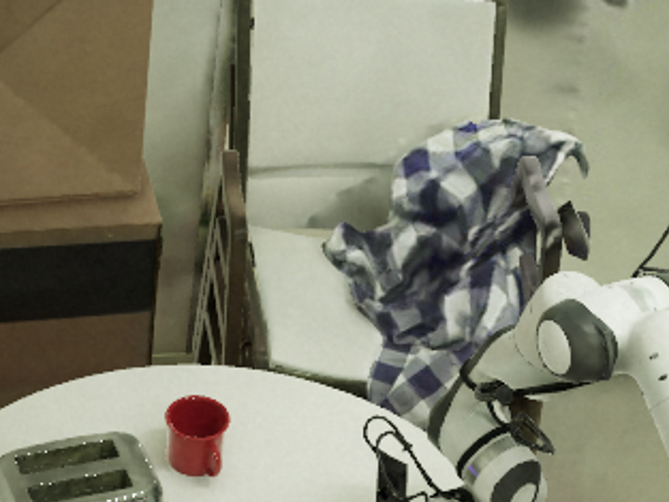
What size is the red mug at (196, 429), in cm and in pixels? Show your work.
True span ~ 11.6 cm
Edge pixels: (192, 476), (199, 395)
Span in the image = sqrt((199 - 192)**2 + (476 - 395)**2) = 81 px
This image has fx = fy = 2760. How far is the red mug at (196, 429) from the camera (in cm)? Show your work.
Depth = focal length * true span / span in the image = 2760 * 11.6 / 81 = 395.3 cm
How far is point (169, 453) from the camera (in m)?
3.932
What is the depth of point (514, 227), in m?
4.616
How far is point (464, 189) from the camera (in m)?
4.634
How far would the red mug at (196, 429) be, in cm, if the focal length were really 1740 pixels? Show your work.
Depth = focal length * true span / span in the image = 1740 * 11.6 / 81 = 249.2 cm
